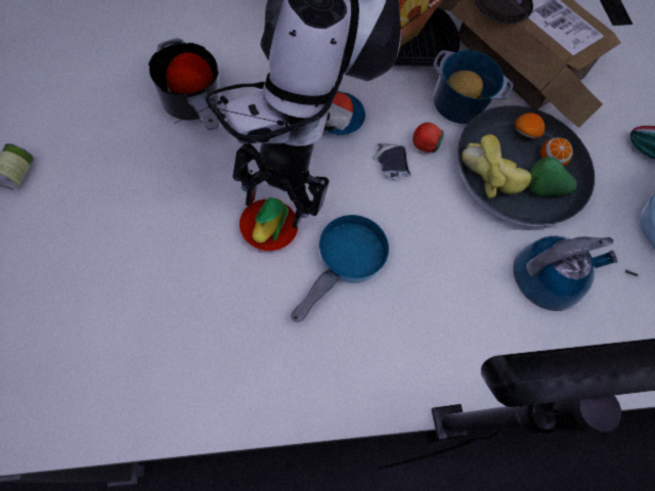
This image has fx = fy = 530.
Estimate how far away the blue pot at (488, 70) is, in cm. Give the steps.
Physical size ≈ 13.6 cm
Edges: (435, 86), (512, 86)
Apparent size = 512 − 435 = 77 px
Distance from the camera = focal length × physical size / apparent size = 530 × 13.6 / 77 = 93.6 cm
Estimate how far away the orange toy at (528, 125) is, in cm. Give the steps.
Physical size ≈ 5.1 cm
Edges: (515, 125), (544, 125)
Apparent size = 544 − 515 = 29 px
Distance from the camera = focal length × physical size / apparent size = 530 × 5.1 / 29 = 93.2 cm
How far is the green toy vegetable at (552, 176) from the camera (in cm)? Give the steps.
Physical size ≈ 6.6 cm
Edges: (552, 157), (552, 195)
Apparent size = 195 − 157 = 38 px
Distance from the camera = focal length × physical size / apparent size = 530 × 6.6 / 38 = 92.1 cm
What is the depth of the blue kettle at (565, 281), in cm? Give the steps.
Physical size ≈ 11.8 cm
Edges: (565, 237), (565, 309)
Apparent size = 309 − 237 = 72 px
Distance from the camera = focal length × physical size / apparent size = 530 × 11.8 / 72 = 86.9 cm
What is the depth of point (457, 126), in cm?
100.4
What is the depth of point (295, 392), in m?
0.77
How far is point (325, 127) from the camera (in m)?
0.78
